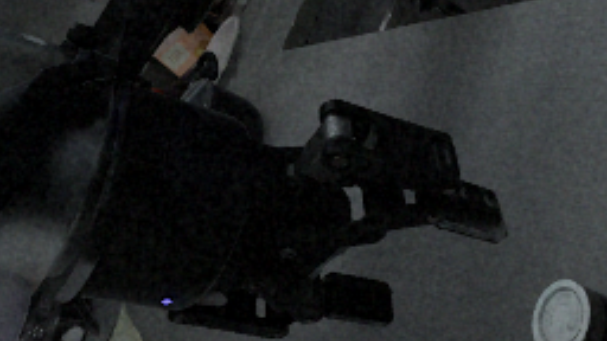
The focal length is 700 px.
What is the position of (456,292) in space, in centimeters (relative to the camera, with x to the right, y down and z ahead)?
(13.1, 10.2, 59.5)

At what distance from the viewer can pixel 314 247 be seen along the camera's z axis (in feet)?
0.926

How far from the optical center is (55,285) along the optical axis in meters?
0.261

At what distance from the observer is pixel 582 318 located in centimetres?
35.0

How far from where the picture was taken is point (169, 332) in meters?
1.195

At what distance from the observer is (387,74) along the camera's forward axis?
87.0 cm

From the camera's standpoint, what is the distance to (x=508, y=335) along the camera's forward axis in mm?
522

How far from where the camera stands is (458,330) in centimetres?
57.5

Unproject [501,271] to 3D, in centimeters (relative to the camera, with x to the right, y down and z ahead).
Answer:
(15.8, 8.0, 55.3)

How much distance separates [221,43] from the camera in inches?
67.22

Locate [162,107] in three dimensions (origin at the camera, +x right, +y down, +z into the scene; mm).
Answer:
(-46, -23, 259)

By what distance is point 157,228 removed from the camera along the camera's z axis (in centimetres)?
24.7

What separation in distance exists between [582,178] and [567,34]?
5.84 inches

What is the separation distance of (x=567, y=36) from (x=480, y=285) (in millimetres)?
227
